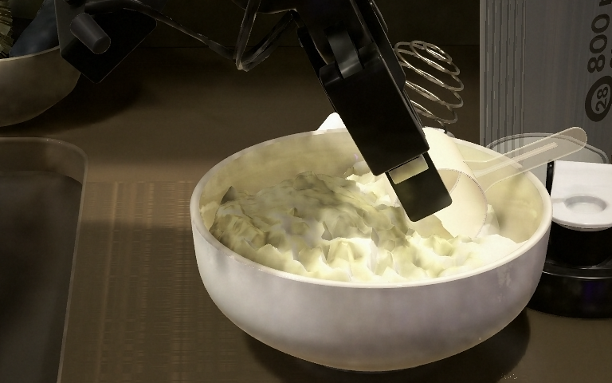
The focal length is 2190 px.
Say the depth of the spot at pixel (566, 324). Report lengths in inches.

41.1

The white bowl at (376, 327) to the silver wire ball at (439, 57), how far, in inches?

7.8

How much farther than the white bowl at (376, 327) is the silver wire ball at (439, 57) from the camera, in inches?

5.9

Can you tell how far the spot at pixel (221, 64) is from the camera, in inches?

52.5

Out of the spot at pixel (233, 144) and the spot at pixel (576, 189), which is closer in?

spot at pixel (576, 189)

